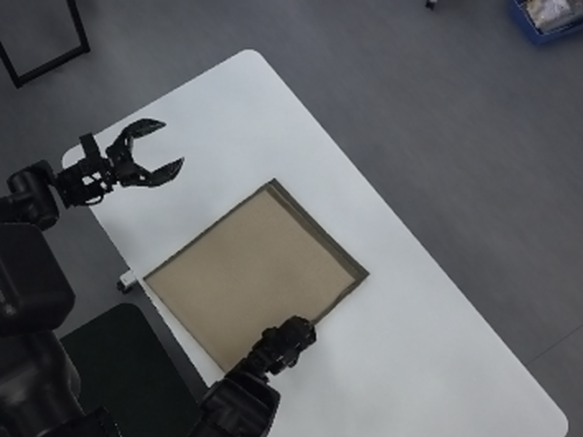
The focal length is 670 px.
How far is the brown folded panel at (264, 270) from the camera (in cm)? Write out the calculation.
Physical size: about 39.6 cm
Endpoints: (191, 334), (318, 224)
Size in the image = sqrt((318 - 191)^2 + (334 - 224)^2) = 168 px
Depth = focal length * physical size / size in the image = 670 * 39.6 / 168 = 157.9 cm
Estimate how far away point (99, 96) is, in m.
2.687
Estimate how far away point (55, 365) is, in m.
0.909
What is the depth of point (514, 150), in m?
2.559
